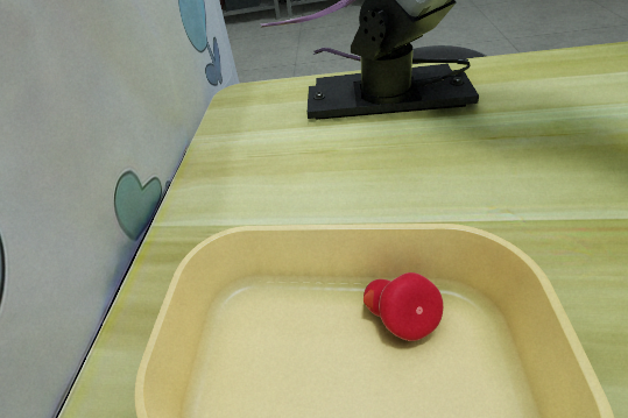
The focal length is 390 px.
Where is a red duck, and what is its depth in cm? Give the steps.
Position in the image: (416, 307)
Endpoints: (384, 324), (428, 280)
Apparent size = √((428 - 384)² + (324 - 280)²) = 62 px
True size ≈ 4.4 cm
Depth = focal length · true size / apparent size = 390 · 4.4 / 62 = 27.7 cm
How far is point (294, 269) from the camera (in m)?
0.321
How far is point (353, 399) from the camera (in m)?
0.252
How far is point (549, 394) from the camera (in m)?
0.214
